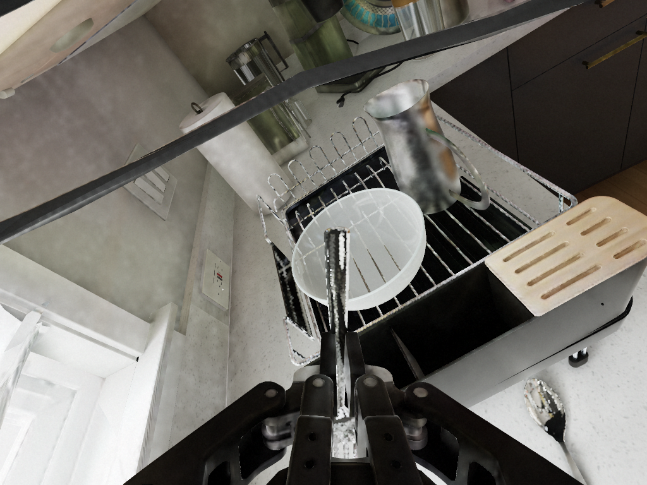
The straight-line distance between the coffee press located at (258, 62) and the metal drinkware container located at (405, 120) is 1002 millimetres.
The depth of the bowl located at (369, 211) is 488 millimetres.
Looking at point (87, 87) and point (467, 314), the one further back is point (87, 87).
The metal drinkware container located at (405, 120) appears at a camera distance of 366 millimetres.
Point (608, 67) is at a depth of 1007 millimetres.
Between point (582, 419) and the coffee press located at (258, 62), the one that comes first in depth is point (582, 419).
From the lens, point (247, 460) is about 119 millimetres away.
